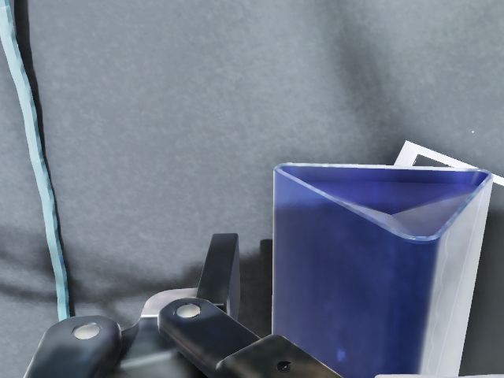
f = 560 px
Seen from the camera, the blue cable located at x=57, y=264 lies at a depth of 21.1 centimeters.
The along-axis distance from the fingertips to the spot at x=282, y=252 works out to 0.8 centimeters.
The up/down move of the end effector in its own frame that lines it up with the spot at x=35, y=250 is 2.2 centimeters down.
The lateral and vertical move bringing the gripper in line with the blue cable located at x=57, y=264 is 11.7 centimeters to the left and 2.6 centimeters down.
